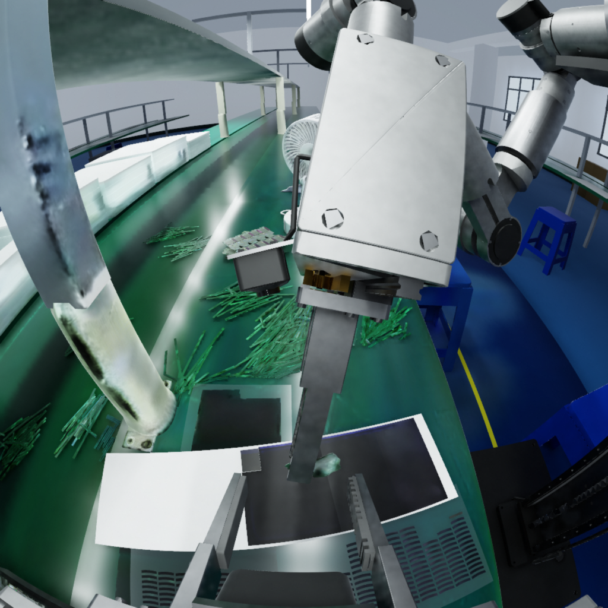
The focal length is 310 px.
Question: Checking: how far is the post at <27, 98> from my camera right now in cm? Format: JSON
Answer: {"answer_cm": 10.9}

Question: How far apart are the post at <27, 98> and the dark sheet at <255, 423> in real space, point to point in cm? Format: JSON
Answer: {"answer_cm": 35.5}

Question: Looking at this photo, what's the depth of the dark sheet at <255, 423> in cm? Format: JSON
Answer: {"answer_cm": 32.5}

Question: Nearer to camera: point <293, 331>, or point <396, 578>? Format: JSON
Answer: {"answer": "point <396, 578>"}

